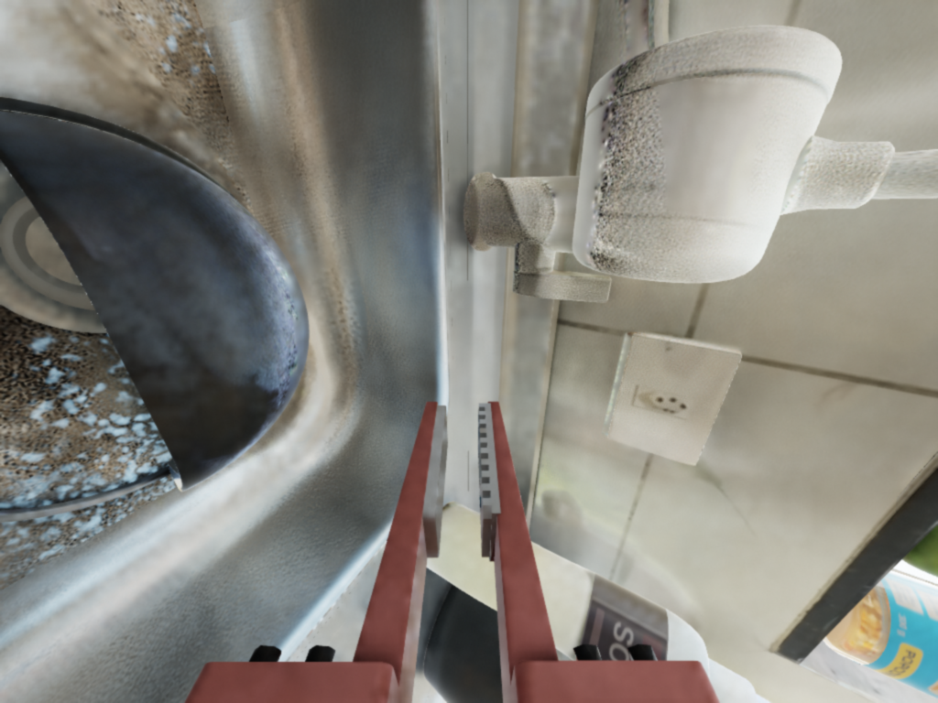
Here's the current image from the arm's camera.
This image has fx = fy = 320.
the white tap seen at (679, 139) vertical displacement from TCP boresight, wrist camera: Up: 90 millimetres
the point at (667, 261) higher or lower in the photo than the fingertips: Higher
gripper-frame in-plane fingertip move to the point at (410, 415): Left: 49 millimetres; down: 109 millimetres
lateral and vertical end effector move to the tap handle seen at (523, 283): Right: 41 millimetres; up: 8 millimetres
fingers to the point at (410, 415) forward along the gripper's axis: 133 millimetres
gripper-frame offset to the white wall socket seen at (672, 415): Right: 185 millimetres; down: 112 millimetres; forward: 137 millimetres
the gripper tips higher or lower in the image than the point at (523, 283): Lower
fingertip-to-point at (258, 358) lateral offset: Left: 94 millimetres
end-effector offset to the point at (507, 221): Right: 27 millimetres; up: 50 millimetres; forward: 141 millimetres
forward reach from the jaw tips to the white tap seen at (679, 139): 70 millimetres
